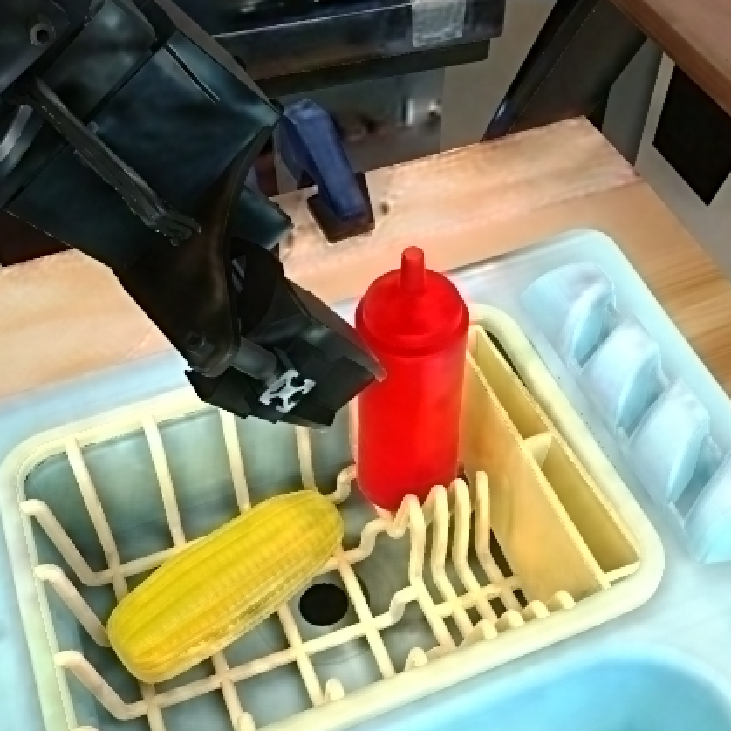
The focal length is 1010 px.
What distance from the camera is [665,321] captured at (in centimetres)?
36.9

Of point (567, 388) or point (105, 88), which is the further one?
point (567, 388)

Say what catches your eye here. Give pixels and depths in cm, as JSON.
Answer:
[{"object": "clamp", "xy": [306, 140], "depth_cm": 51.4}, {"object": "yellow dish rack", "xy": [569, 580], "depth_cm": 31.0}, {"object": "yellow corn cob", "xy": [163, 634], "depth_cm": 31.3}]

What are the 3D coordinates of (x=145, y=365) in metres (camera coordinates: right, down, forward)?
(-0.078, 0.000, 0.361)

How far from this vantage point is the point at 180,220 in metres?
0.186

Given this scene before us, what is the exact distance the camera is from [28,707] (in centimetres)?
28.3

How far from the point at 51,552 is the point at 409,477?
12.8cm

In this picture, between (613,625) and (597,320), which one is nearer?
(613,625)

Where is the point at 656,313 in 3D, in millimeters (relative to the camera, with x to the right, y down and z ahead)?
(108, -19, 372)

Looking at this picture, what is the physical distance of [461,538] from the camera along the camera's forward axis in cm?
33.7

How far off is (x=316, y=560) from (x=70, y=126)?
0.196 m

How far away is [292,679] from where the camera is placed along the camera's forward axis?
34.1 cm

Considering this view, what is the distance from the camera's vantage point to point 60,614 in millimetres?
332

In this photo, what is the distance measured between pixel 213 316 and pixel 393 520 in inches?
6.55

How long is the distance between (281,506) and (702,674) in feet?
0.470

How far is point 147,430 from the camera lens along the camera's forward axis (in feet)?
1.103

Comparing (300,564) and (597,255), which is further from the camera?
(597,255)

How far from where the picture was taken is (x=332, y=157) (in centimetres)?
51.8
